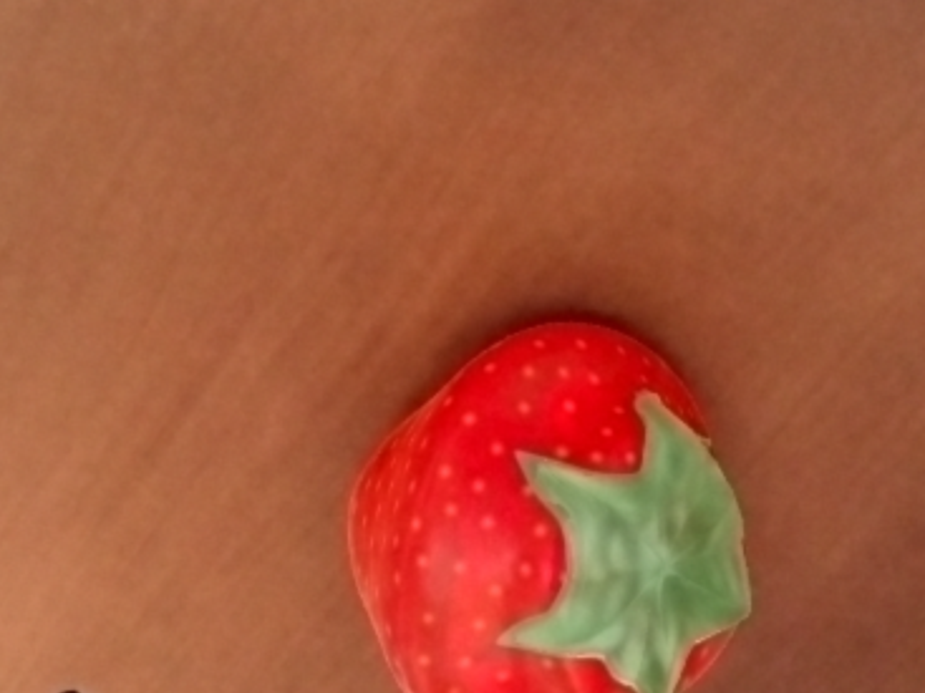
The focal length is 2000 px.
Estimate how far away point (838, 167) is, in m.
0.189
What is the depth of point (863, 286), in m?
0.200
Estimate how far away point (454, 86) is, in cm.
18.4
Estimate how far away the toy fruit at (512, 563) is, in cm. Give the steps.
Real span: about 3.6 cm
Edges: (378, 637), (715, 454)
Apparent span = sqrt((715 - 378)^2 + (637 - 454)^2) = 383 px
Depth = focal length * real span / apparent span = 2000 * 3.6 / 383 = 18.8 cm
